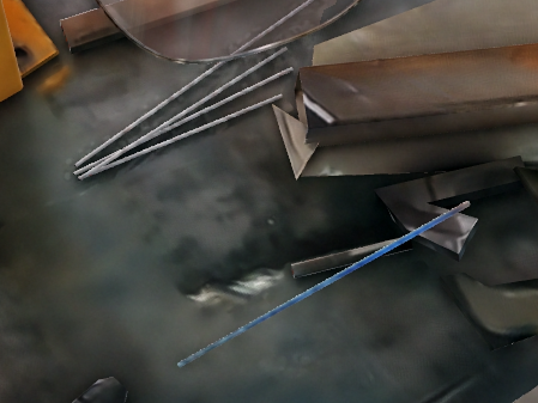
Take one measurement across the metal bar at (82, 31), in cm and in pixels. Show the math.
True size ≈ 4.0 cm
Edge pixels: (64, 37), (111, 22)
Apparent size = √((111 − 64)² + (37 − 22)²) = 49 px
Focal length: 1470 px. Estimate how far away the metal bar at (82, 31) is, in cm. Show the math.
Depth = focal length × true size ÷ apparent size = 1470 × 4.0 ÷ 49 = 120.0 cm
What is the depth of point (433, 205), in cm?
115.2
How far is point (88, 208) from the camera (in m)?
1.164
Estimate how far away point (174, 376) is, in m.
1.124
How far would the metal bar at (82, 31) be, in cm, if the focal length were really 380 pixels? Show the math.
Depth = focal length × true size ÷ apparent size = 380 × 4.0 ÷ 49 = 31.0 cm
